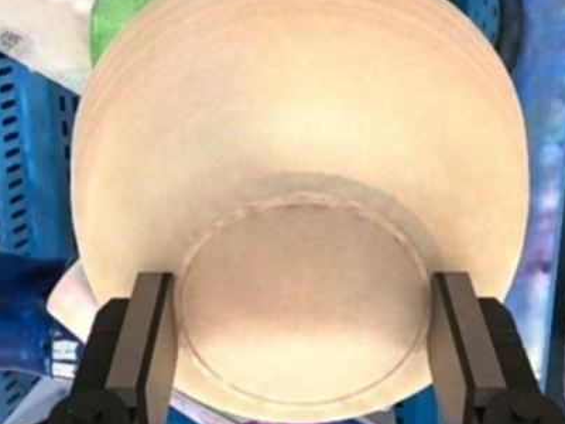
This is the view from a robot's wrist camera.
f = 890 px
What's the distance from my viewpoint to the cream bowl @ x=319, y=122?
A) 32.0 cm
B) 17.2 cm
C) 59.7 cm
B
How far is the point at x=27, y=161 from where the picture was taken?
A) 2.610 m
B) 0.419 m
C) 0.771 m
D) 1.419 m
B
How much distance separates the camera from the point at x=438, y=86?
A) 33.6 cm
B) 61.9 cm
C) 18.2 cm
C
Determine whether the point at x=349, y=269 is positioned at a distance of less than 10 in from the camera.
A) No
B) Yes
B
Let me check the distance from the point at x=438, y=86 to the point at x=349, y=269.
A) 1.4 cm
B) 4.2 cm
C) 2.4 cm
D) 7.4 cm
B
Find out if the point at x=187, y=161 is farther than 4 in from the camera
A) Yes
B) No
A
